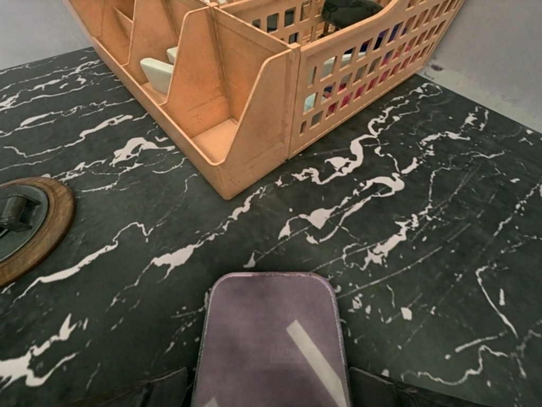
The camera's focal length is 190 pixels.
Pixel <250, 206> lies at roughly 0.158 m from the camera.
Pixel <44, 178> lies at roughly 0.164 m from the camera.
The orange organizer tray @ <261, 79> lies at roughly 0.102 m from the camera.
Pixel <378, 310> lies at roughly 0.121 m from the camera.
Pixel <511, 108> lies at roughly 0.226 m from the camera.
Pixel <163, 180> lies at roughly 0.171 m from the camera.
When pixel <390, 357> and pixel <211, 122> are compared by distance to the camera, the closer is pixel <390, 357>.
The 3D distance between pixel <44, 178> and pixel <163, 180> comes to 0.098 m.
